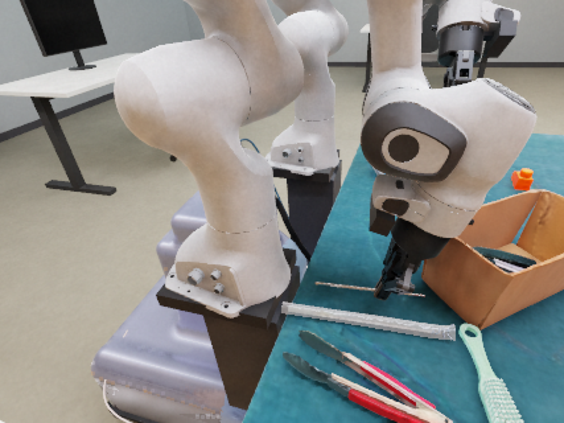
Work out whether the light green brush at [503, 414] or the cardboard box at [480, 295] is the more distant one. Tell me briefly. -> The cardboard box is the farther one.
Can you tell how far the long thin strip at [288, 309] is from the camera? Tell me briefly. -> Around 55.6cm.
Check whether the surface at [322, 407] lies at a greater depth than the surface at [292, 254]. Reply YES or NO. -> NO.
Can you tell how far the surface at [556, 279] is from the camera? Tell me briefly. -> Depth: 50.0cm.
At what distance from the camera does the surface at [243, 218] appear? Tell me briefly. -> 47.6cm, roughly.
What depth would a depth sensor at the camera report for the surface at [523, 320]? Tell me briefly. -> Around 51.4cm.
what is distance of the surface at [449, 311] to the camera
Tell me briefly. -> 53.9cm.
